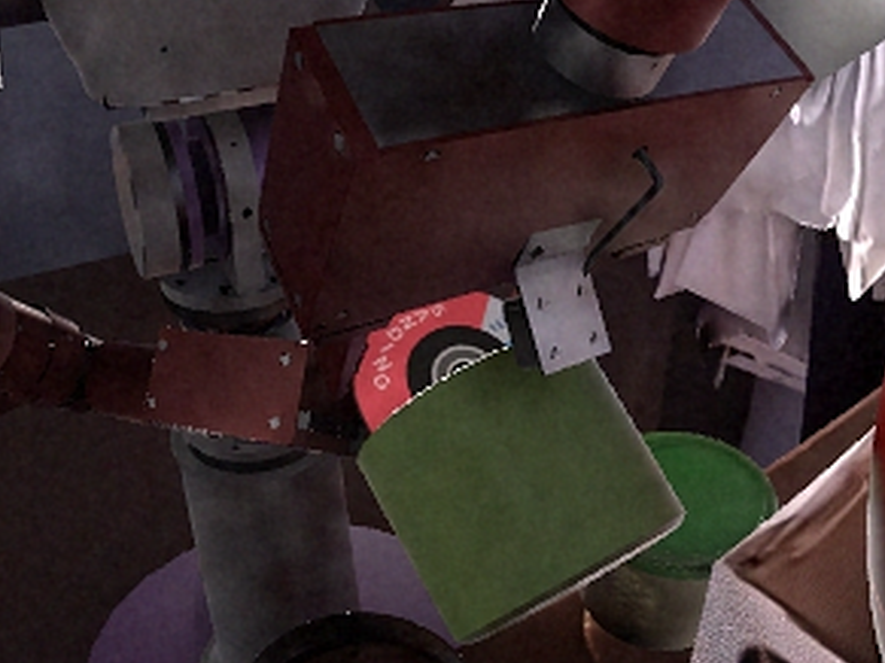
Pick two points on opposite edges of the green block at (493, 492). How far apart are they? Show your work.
Actual size ≈ 9.7 cm
Opposite edges: (401, 545), (629, 415)
Apparent size = sqrt((629 - 401)^2 + (545 - 415)^2) = 262 px
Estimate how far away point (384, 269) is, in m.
0.223
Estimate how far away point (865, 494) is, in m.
0.340
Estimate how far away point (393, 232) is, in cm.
20.8
